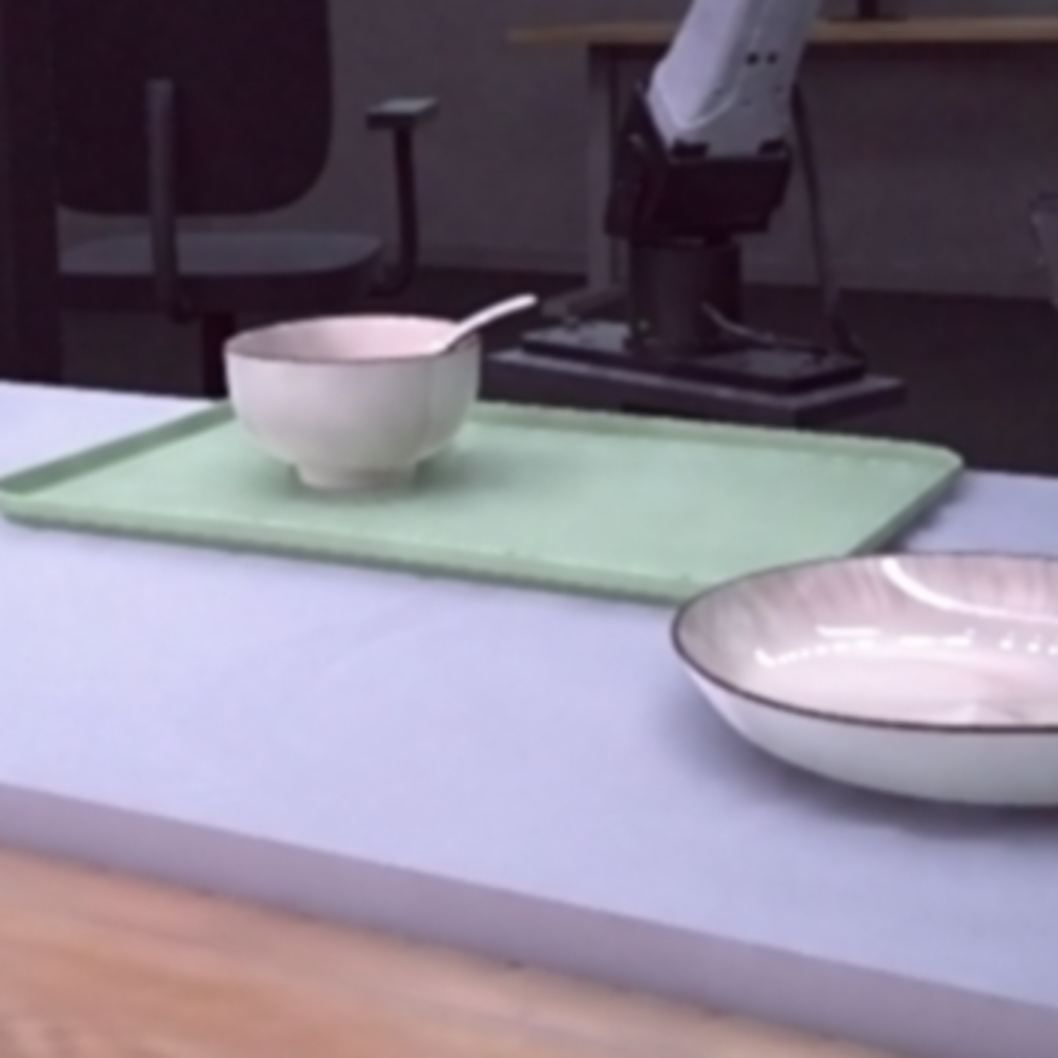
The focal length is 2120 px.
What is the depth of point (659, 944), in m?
0.521
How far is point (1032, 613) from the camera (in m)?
0.707
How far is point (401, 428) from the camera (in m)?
0.918
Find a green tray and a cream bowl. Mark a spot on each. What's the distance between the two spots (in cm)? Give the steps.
Green tray: at (701, 525), depth ≈ 87.4 cm
Cream bowl: at (353, 383), depth ≈ 90.8 cm
Offset in the image plane ≈ 15.4 cm
Depth offset = 90.8 − 87.4 = 3.4 cm
Straight-line distance = √(offset in the image plane² + depth offset²) = √(15.4² + 3.4²) = 15.8 cm
